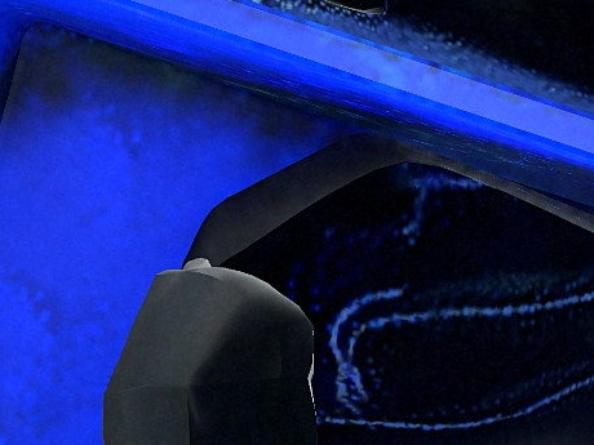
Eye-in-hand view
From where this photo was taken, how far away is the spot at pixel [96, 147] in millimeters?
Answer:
624 mm
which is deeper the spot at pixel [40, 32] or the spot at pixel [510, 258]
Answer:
the spot at pixel [40, 32]
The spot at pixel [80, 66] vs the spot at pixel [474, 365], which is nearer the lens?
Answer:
the spot at pixel [474, 365]
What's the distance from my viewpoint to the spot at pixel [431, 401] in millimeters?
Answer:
466 mm
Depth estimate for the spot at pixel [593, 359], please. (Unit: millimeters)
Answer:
478 mm
